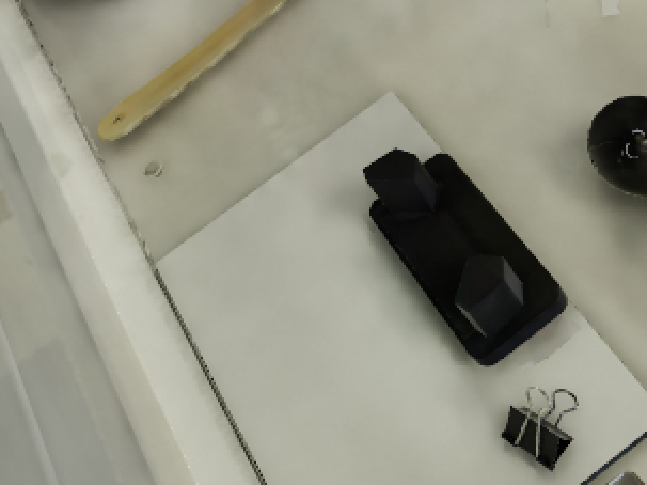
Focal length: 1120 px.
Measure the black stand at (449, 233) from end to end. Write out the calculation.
True span ≈ 13.9 cm
Opposite edges: (388, 152), (529, 339)
Span in the image = √((529 − 388)² + (339 − 152)²) = 234 px
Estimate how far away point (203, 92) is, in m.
0.836
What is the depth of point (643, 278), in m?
0.629
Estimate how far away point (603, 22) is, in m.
0.748
